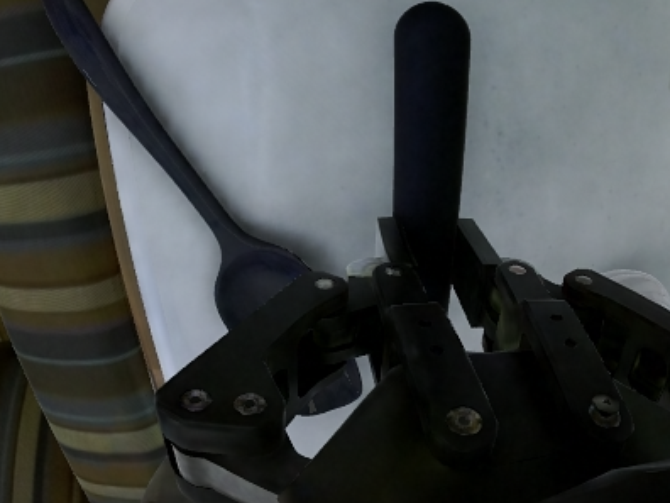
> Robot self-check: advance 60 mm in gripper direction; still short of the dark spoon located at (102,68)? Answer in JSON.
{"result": false}
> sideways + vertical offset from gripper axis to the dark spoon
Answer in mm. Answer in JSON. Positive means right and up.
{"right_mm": -123, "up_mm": 61}
